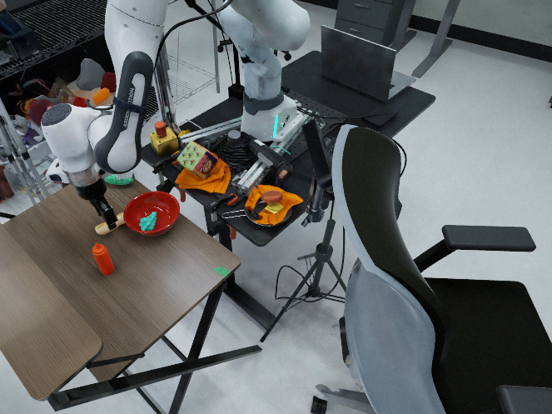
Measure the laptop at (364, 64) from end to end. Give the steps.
Physical size: about 38.5 cm
Opposite edges: (321, 46), (410, 84)
Apparent size = sqrt((410 - 321)^2 + (84 - 46)^2) = 97 px
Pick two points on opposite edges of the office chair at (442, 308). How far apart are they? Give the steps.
Physical size: about 59.6 cm
Opposite edges: (344, 299), (540, 317)
Apparent size = sqrt((540 - 344)^2 + (317 - 299)^2) = 197 px
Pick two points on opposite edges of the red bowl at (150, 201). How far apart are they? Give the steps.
Physical size: about 15.8 cm
Opposite edges: (123, 213), (178, 213)
Apparent size = 178 - 123 = 55 px
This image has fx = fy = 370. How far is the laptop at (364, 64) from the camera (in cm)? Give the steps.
Distance = focal length * physical size / apparent size = 370 * 38.5 / 97 = 146.9 cm
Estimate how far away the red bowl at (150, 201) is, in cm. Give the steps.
Distance = focal length * physical size / apparent size = 370 * 15.8 / 55 = 106.3 cm
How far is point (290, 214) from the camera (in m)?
1.047
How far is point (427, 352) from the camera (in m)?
0.604
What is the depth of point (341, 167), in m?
0.655
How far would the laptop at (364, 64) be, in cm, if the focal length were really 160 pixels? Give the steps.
Distance = focal length * physical size / apparent size = 160 * 38.5 / 97 = 63.5 cm
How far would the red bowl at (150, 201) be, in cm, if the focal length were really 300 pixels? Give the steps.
Distance = focal length * physical size / apparent size = 300 * 15.8 / 55 = 86.2 cm
